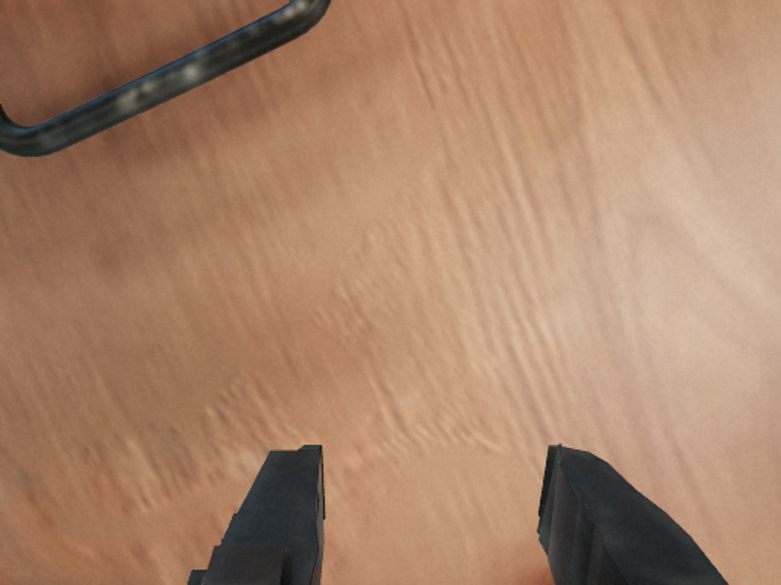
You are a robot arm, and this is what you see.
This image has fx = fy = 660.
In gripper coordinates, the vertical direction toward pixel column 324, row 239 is up.
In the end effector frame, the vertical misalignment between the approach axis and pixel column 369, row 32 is 11 cm up.
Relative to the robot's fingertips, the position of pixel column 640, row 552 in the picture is lower.
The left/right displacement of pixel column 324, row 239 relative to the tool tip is 3 cm left.
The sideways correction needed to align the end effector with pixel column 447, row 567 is 1 cm right.
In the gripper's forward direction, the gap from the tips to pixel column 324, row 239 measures 8 cm.
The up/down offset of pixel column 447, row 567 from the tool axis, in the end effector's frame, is 8 cm down.
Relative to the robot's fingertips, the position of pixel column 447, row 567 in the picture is lower.
